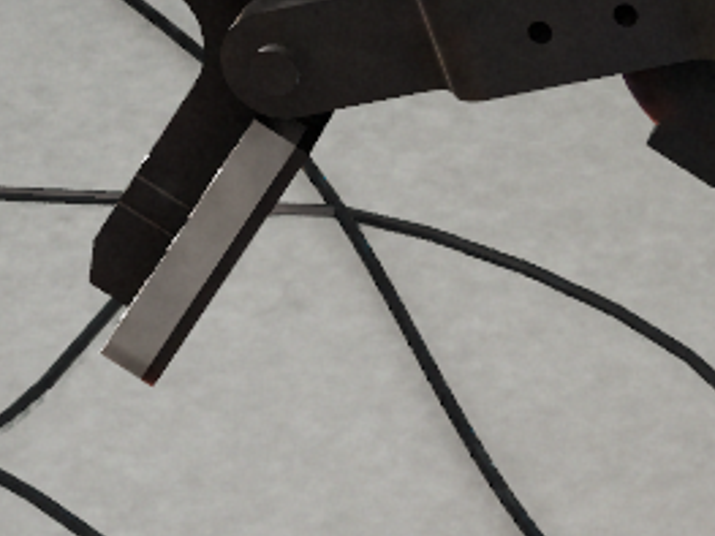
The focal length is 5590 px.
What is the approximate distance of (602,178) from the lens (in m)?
1.675

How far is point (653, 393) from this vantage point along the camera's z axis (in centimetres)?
158.2

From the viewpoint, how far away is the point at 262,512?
154.1 cm

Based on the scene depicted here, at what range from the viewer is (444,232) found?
1646 millimetres

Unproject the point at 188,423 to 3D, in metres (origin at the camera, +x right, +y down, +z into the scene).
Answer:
(-0.048, 0.044, 1.578)

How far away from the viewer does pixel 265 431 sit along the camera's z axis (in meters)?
1.573

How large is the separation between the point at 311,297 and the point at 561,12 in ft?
3.563

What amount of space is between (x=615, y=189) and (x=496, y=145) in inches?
1.72

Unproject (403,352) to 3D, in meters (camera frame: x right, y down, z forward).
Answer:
(0.013, 0.024, 1.603)

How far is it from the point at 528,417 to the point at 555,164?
13.1 cm

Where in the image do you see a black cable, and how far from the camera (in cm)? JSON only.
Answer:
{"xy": [387, 292], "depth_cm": 162.0}

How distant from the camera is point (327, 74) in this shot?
559mm

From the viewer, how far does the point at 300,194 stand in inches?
65.87

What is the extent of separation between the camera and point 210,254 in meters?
0.575
